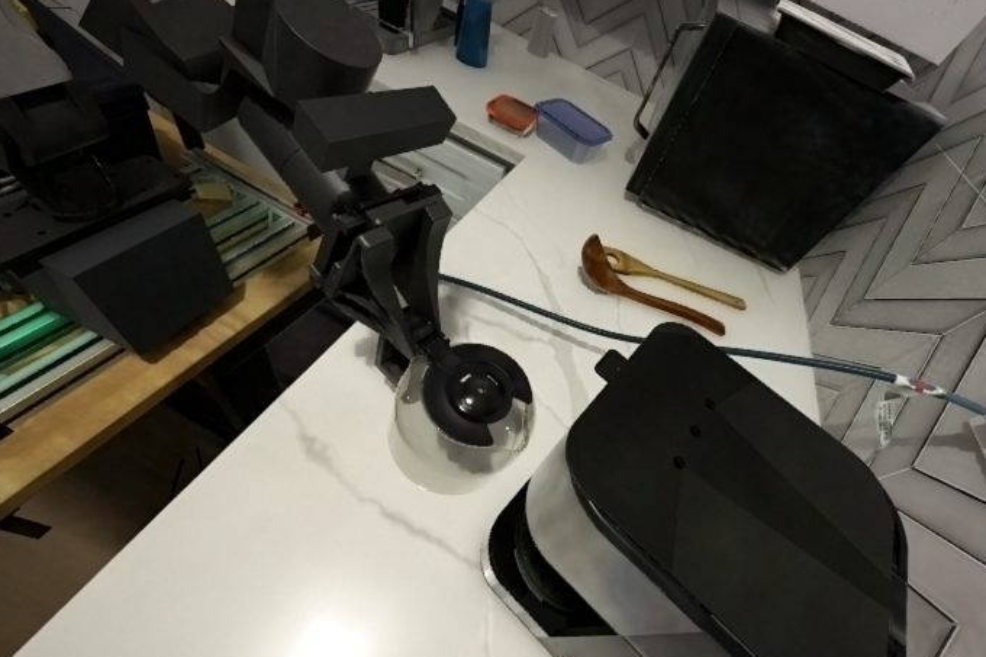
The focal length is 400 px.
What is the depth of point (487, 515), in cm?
38.2
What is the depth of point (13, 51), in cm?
31.4
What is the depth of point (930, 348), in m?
0.49
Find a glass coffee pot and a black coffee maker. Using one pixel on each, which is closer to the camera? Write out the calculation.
Glass coffee pot: at (469, 440), depth ≈ 29.9 cm
Black coffee maker: at (728, 540), depth ≈ 17.1 cm
Comparison: 17.1 < 29.9
Closer: black coffee maker
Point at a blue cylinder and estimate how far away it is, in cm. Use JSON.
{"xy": [477, 2], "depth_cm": 90.6}
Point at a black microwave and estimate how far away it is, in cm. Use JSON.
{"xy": [744, 100], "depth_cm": 63.3}
